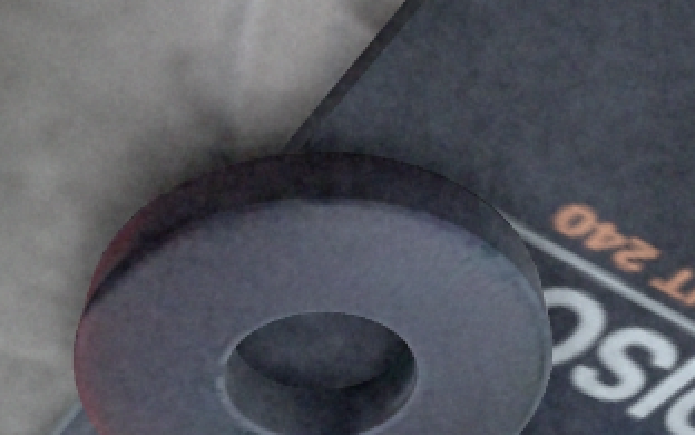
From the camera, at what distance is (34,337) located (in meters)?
0.23

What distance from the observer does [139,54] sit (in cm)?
18.3

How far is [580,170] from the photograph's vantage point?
0.634ft

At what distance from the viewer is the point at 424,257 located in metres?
0.19

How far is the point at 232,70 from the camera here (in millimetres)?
185

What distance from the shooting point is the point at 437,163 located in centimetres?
19.2

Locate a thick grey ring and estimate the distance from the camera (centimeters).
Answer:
(277,233), 18.4 centimeters

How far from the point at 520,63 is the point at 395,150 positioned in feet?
0.10

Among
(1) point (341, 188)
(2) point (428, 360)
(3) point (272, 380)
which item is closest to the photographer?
(1) point (341, 188)

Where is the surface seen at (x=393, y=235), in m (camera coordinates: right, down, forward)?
(0.009, 0.003, 0.185)

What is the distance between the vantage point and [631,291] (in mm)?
215

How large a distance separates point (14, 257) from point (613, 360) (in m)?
0.13

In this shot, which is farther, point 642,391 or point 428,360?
point 642,391

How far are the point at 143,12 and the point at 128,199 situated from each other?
0.04 meters

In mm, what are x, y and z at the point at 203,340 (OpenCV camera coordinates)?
(-27, 24, 202)

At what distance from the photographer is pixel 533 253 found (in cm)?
20.7

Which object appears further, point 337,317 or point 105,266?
point 337,317

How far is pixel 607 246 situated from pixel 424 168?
0.149 feet
